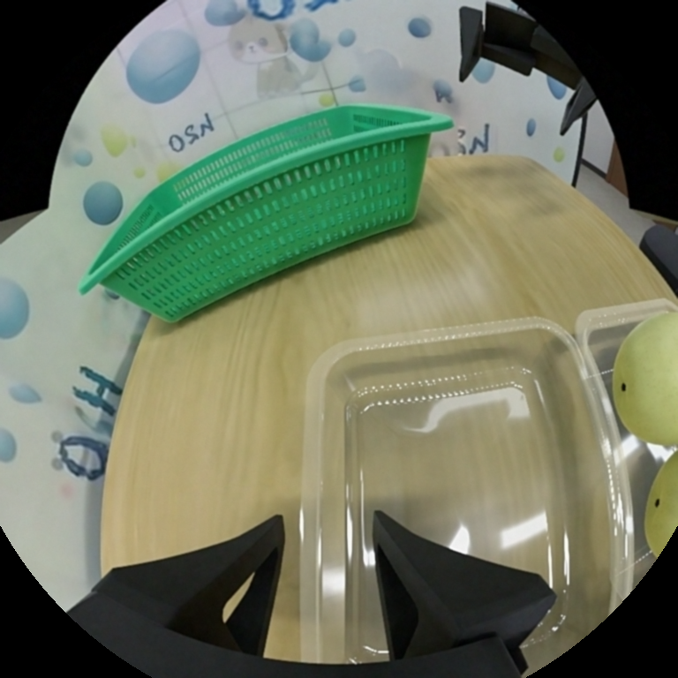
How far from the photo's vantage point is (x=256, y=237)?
192mm

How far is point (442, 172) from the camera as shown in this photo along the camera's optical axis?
30.1cm

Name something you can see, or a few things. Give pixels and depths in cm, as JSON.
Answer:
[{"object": "green plastic basket", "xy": [296, 236], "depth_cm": 20.5}]

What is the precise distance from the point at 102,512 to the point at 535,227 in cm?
50.3

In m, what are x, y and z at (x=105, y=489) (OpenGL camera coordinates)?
(-0.217, -0.140, -0.151)

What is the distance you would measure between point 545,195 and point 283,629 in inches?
18.72

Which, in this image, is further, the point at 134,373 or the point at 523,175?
the point at 523,175

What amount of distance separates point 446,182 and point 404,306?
0.728ft

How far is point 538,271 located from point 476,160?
0.27 metres

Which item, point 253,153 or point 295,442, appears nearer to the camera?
point 295,442

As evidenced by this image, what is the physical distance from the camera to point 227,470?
147mm

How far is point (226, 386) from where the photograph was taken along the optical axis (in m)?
0.18

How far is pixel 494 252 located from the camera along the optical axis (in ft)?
0.64

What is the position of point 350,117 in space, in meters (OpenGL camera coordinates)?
(0.017, 0.310, -0.283)

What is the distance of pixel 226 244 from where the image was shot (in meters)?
0.18

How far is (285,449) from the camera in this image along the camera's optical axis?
0.15m

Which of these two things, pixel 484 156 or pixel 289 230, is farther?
pixel 484 156

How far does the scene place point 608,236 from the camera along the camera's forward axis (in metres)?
0.17
